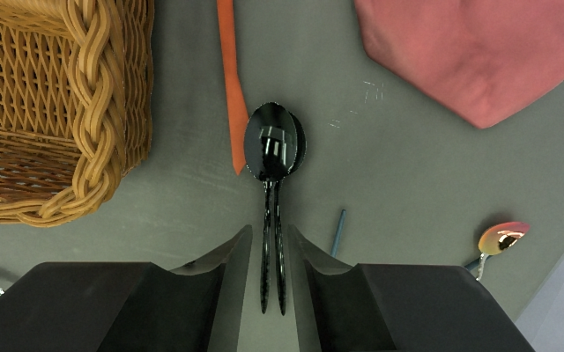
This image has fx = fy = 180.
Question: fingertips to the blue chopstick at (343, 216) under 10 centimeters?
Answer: yes

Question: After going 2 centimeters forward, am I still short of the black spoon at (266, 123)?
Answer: yes

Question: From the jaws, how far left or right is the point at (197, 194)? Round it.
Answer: 6 centimeters left

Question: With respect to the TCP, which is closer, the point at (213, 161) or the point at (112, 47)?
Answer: the point at (213, 161)

